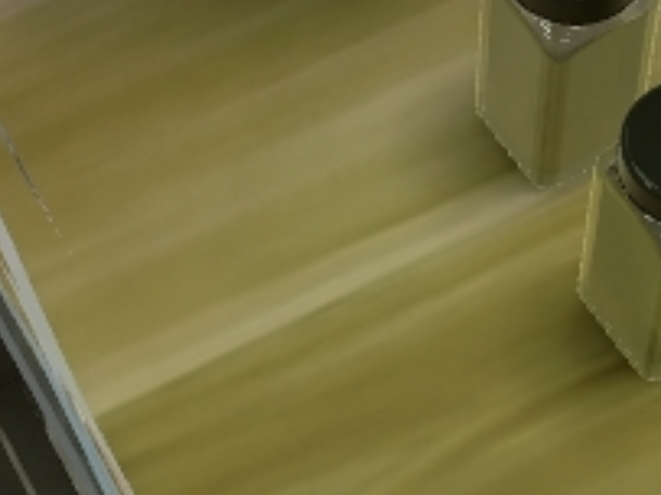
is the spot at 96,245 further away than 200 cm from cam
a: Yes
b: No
b
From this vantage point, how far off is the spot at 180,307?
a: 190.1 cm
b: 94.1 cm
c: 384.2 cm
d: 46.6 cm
b
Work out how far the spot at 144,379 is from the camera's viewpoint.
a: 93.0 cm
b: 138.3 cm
a
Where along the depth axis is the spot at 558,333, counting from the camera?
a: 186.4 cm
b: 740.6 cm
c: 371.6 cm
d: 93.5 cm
d
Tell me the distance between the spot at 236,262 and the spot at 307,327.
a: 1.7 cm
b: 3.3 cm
b
